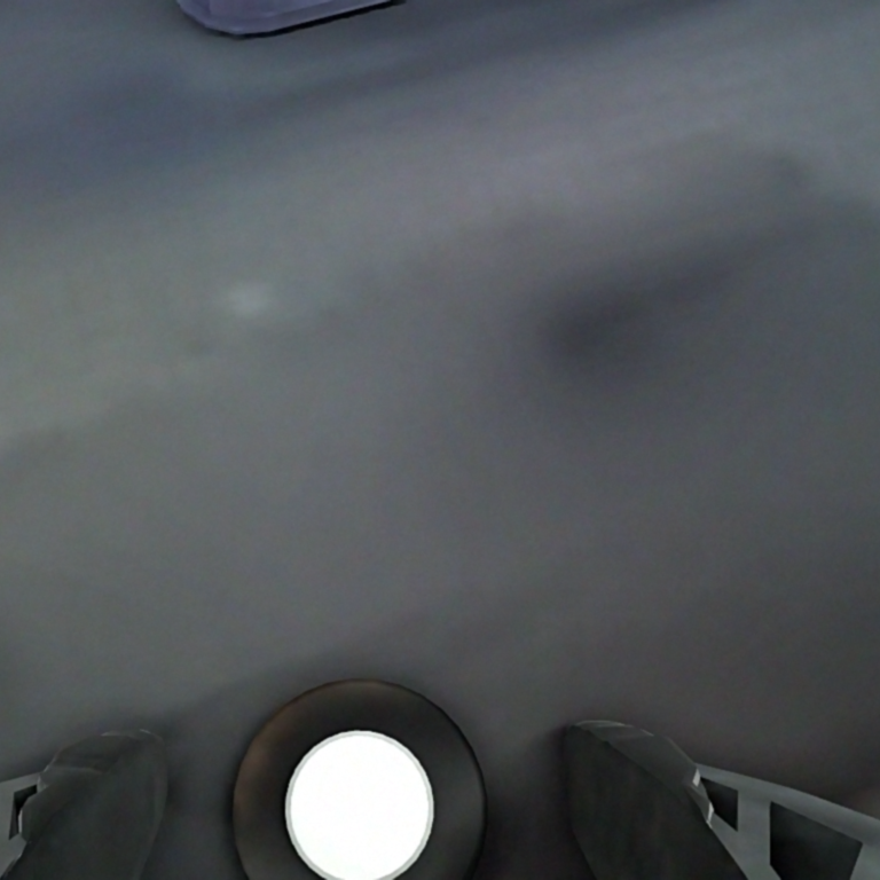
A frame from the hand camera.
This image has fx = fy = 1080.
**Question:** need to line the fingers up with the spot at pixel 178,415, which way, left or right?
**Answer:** Left

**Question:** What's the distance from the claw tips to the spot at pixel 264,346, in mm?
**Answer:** Around 57 mm

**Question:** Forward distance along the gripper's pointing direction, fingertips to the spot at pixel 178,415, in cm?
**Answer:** Around 2.5 cm

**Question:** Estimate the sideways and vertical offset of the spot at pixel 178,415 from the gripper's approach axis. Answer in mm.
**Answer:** Left 24 mm, up 38 mm

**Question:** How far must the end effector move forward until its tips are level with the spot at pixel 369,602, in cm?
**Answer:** Around 1.3 cm

